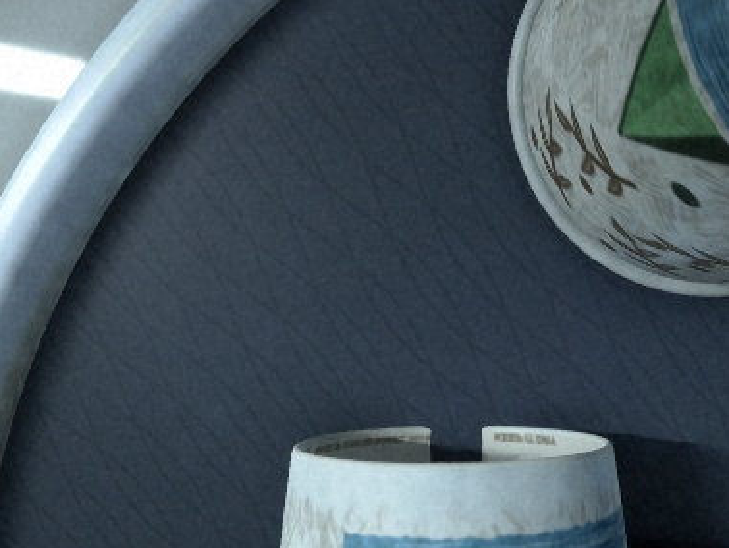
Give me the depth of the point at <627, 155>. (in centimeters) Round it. 10 centimeters
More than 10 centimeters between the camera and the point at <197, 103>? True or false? true
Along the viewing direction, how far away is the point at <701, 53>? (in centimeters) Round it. 7 centimeters
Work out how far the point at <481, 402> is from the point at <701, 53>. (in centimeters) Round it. 11 centimeters
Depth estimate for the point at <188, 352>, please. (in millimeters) 174 millimeters
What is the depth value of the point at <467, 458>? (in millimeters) 167 millimeters
